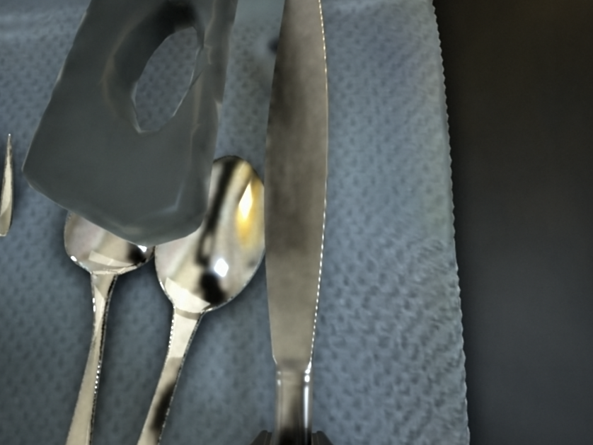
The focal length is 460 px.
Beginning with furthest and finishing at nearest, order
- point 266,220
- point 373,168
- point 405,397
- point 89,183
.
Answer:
point 373,168 → point 405,397 → point 266,220 → point 89,183

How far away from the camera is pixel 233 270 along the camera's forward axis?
5.99 inches

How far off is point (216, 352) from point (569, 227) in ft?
0.446

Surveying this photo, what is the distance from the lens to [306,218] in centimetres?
12.2

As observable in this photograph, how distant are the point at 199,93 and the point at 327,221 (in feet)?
0.276

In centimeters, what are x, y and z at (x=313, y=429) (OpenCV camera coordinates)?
(0.5, 6.6, 14.7)

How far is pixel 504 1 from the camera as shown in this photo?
19.9 cm

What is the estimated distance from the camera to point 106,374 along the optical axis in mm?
156

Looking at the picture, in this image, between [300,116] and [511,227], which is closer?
[300,116]

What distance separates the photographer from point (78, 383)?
15.5 centimetres

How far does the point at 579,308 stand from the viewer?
16.5cm

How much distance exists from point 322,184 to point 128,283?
0.084 m

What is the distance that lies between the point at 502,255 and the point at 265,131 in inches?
3.92

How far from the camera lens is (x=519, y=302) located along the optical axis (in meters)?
0.166

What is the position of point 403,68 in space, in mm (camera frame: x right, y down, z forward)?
(41, -59, 176)

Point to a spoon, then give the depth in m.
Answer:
[115, 253], 0.154 m

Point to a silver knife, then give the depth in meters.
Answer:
(301, 105), 0.129 meters

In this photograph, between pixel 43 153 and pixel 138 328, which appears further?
pixel 138 328

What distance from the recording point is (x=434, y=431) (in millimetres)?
142
